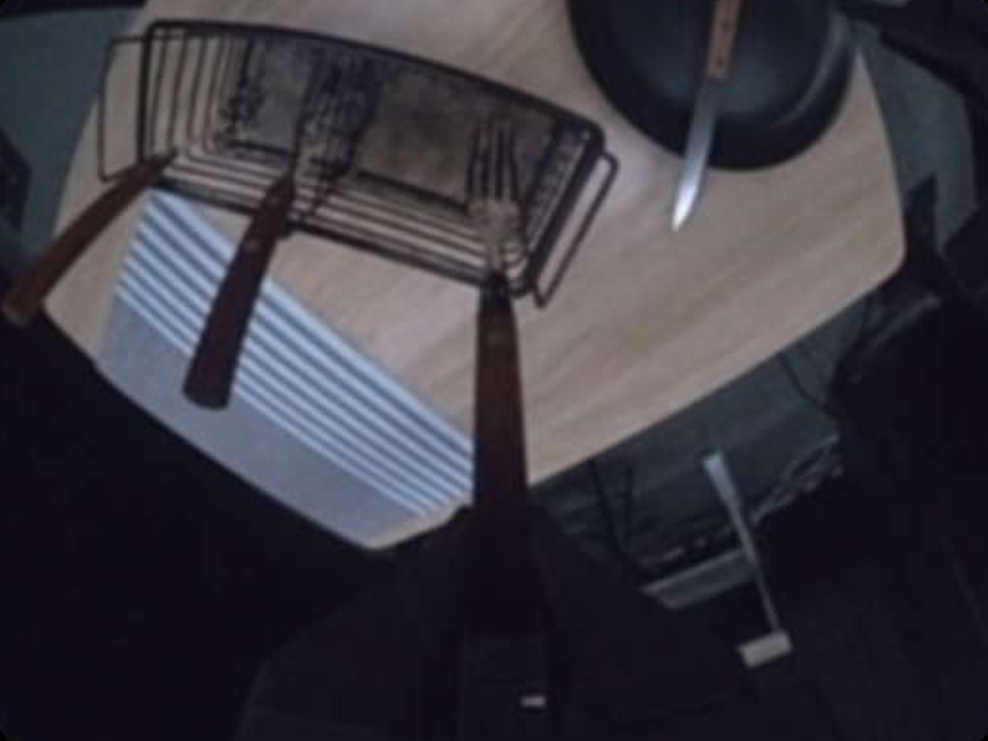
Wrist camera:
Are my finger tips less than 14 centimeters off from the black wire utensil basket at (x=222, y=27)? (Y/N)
N
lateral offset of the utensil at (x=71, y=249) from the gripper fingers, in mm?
Left 165 millimeters
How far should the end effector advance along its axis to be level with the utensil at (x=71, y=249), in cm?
2 centimeters
